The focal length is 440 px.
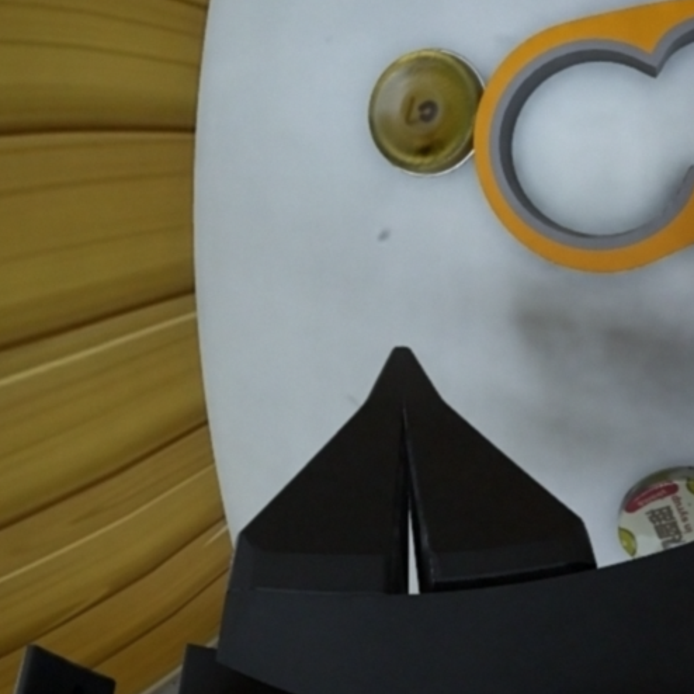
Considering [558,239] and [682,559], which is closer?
[682,559]

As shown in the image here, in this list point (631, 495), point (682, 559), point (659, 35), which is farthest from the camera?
point (631, 495)

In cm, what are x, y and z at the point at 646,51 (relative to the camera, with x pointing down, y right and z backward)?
(-9.4, 9.6, -9.5)

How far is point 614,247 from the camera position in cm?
12.6

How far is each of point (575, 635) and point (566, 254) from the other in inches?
5.17

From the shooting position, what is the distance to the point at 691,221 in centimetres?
10.6

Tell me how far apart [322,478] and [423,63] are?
6.58 inches

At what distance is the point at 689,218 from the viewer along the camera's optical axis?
0.349 ft

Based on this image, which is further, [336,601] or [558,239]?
[558,239]

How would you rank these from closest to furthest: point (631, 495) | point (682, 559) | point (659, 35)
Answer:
point (682, 559) → point (659, 35) → point (631, 495)

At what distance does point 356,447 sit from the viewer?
0.227ft

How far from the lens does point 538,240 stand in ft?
0.468

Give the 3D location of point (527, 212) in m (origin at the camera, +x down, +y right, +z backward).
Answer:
(-0.047, 0.064, -0.142)

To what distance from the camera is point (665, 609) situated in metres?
0.034

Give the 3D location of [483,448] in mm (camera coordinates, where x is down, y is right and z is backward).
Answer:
(16, 21, -64)

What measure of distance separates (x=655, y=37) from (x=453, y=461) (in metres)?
0.145

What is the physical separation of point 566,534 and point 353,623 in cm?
2.6

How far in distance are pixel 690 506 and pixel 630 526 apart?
2.9cm

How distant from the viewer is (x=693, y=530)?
0.141 metres

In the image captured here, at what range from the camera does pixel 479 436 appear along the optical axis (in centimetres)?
6.8

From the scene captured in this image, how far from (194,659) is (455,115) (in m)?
0.194

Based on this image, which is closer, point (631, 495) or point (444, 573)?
point (444, 573)

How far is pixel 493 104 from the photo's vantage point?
13.5 cm
